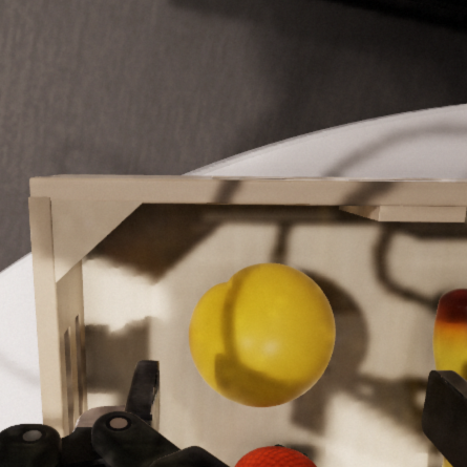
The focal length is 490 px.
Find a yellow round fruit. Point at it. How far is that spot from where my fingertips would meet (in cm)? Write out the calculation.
Where the fingertips would meet: pixel (283, 374), depth: about 16.9 cm
Yellow round fruit: pixel (290, 322), depth: about 18.4 cm
Ahead = object depth - fingertip depth = 18.4 - 16.9 = 1.5 cm
Right of the fingertips: about 0.6 cm
Down from the fingertips: about -1.7 cm
Total distance = sqrt(ahead^2 + right^2 + down^2) = sqrt(1.5^2 + 0.6^2 + (-1.7)^2) = 2.3 cm
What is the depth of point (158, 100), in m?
0.92
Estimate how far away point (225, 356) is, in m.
0.19
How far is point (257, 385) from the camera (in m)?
0.19
